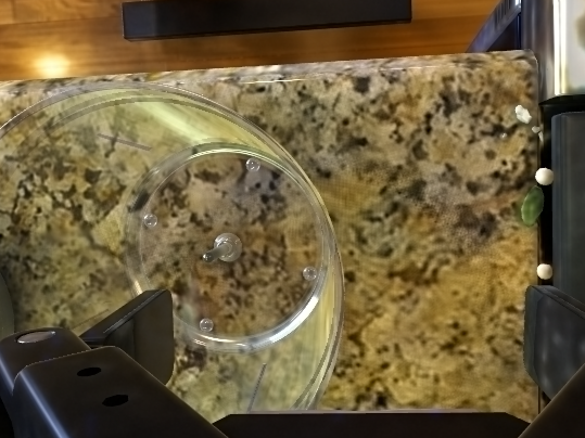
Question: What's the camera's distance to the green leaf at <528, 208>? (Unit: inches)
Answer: 9.2 in

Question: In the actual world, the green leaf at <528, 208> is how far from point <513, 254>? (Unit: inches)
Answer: 0.9 in

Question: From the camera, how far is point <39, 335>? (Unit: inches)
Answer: 3.2 in

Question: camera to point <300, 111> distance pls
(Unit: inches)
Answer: 9.9 in

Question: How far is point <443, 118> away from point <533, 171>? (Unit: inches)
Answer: 2.0 in

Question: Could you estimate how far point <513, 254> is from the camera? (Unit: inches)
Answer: 9.5 in

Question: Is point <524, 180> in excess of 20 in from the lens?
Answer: Nope

